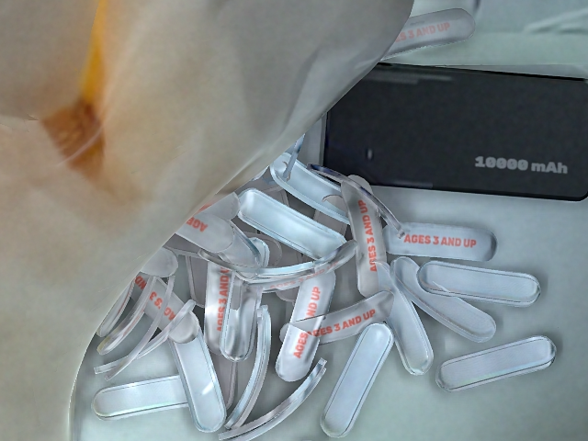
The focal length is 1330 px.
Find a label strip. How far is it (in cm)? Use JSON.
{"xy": [351, 385], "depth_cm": 80.2}
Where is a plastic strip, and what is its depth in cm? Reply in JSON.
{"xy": [123, 393], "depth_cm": 79.6}
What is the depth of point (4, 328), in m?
0.668
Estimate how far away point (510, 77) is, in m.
0.814
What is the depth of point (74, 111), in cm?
64.8
